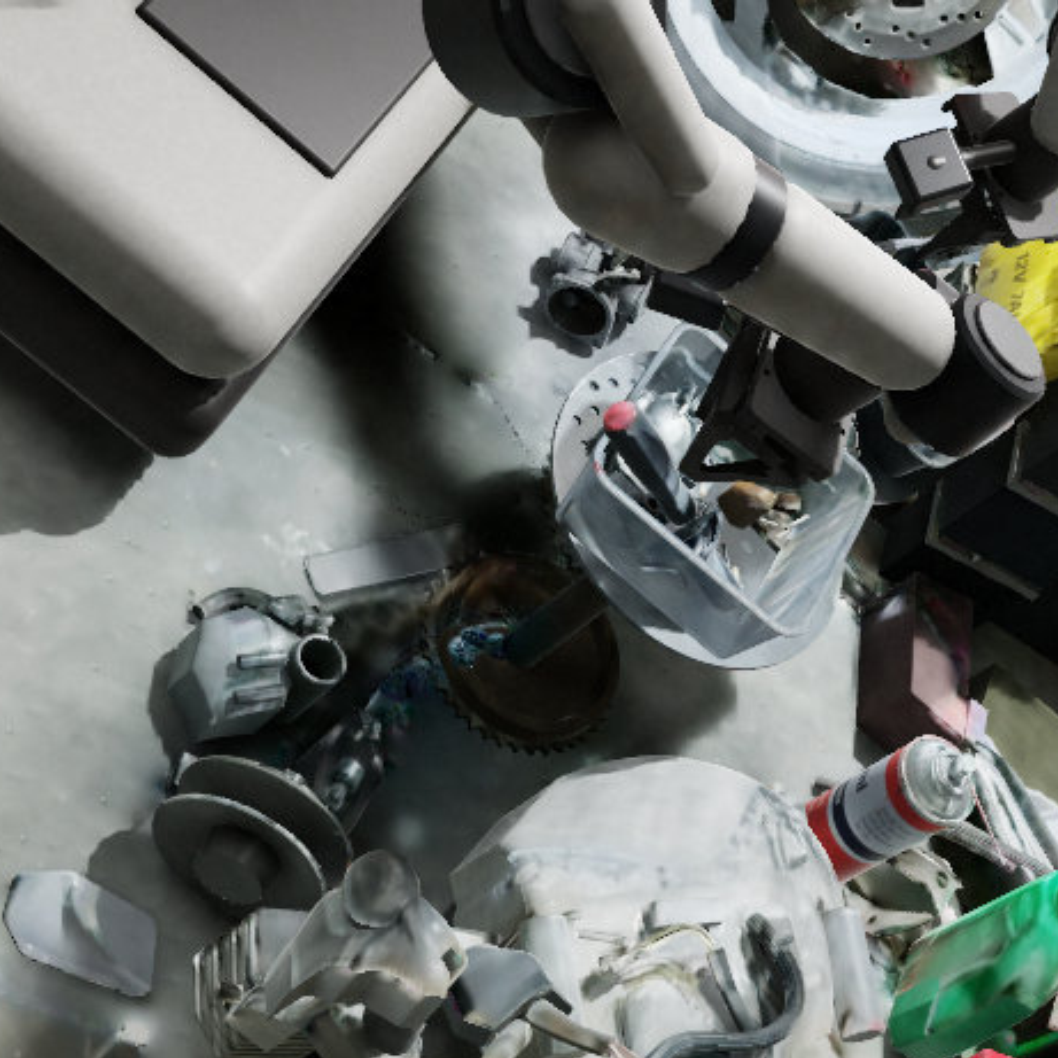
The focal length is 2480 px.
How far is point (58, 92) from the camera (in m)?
1.428
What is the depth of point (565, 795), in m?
1.526
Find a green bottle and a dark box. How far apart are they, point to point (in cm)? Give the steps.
Green bottle: pixel (1033, 946), depth ~ 171.0 cm
Dark box: pixel (896, 641), depth ~ 189.7 cm
Difference across the image ~ 23.2 cm
Depth difference = 189.7 - 171.0 = 18.7 cm
Total distance = sqrt(difference across the image**2 + depth difference**2) = sqrt(23.2**2 + 18.7**2) = 29.8 cm
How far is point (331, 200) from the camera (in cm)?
152.4
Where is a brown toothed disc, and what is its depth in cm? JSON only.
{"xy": [529, 671], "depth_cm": 172.2}
